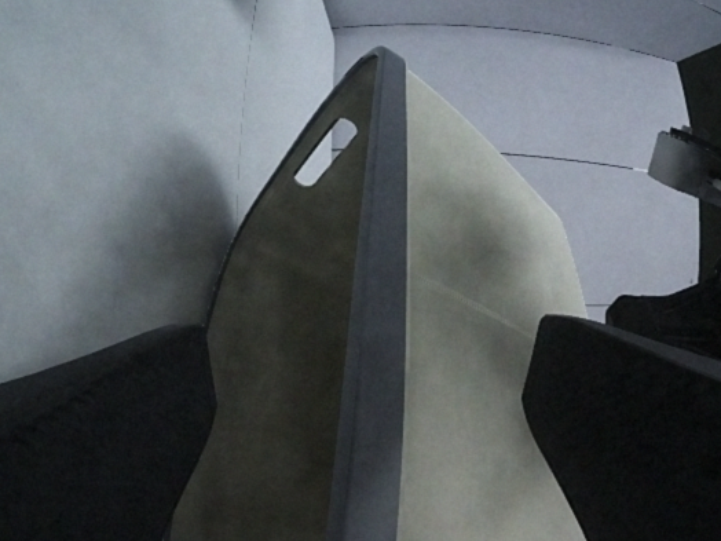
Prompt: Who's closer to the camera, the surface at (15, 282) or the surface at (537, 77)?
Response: surface at (15, 282)

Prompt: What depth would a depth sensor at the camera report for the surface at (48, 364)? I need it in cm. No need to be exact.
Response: 15

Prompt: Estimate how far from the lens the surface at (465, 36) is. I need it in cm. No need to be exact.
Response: 96

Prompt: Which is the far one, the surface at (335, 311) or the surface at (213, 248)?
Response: surface at (335, 311)

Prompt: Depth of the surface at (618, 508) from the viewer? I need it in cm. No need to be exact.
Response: 4

